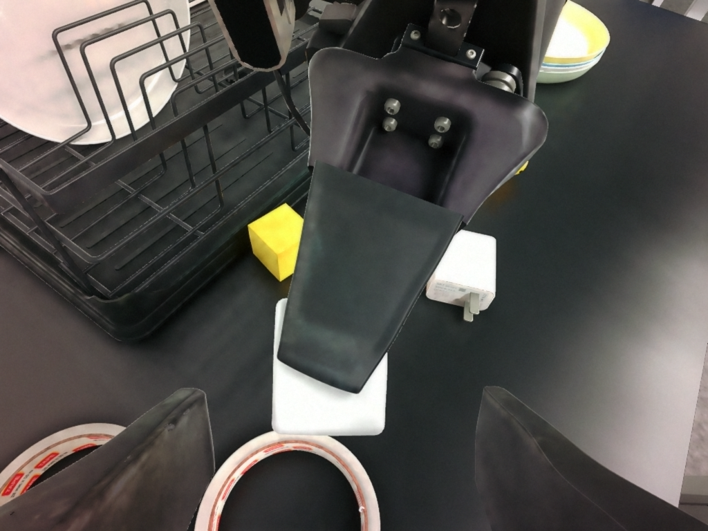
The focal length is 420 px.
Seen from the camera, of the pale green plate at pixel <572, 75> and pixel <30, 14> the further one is the pale green plate at pixel <572, 75>.
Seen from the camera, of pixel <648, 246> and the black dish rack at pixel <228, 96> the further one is pixel <648, 246>.
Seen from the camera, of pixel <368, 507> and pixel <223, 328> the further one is pixel <223, 328>.
